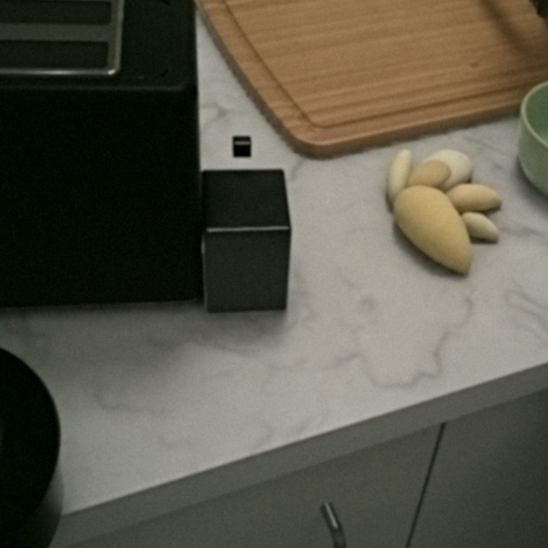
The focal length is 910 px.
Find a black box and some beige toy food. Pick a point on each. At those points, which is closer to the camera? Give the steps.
Black box: pixel (257, 262), depth ≈ 59.2 cm
Beige toy food: pixel (444, 191), depth ≈ 71.7 cm
Comparison: 59.2 < 71.7
Closer to the camera: black box
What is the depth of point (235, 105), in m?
0.79
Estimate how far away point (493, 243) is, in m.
0.71
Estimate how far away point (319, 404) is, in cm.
58.5
